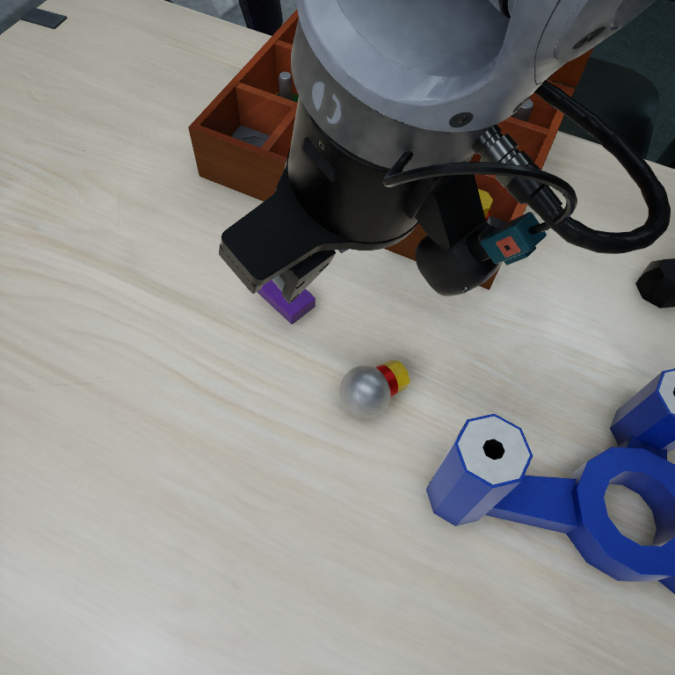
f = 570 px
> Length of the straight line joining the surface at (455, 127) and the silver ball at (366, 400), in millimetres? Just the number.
213
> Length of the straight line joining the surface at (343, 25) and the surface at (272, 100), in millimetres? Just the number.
326
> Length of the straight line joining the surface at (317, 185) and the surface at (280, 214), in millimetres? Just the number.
26
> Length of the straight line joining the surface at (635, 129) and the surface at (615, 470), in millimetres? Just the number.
603
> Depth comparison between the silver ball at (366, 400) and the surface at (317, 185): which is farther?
silver ball at (366, 400)
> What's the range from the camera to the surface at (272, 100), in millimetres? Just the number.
463
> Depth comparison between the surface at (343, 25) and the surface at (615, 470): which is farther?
surface at (615, 470)
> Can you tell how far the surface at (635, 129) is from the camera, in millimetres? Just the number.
766
